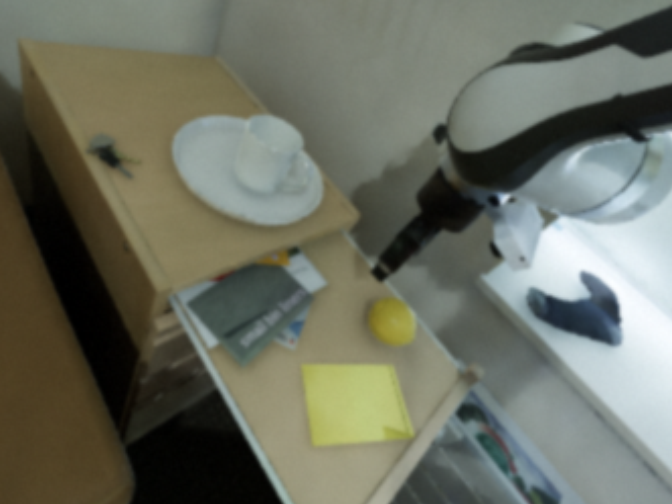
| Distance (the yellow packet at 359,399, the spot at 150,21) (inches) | 38.0 |
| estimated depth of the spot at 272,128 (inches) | 22.6 |
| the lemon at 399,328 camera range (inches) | 21.1 |
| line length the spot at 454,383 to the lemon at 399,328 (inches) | 5.7 |
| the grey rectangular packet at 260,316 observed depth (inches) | 19.4 |
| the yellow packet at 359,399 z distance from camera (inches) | 19.7 |
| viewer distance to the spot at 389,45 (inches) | 25.6 |
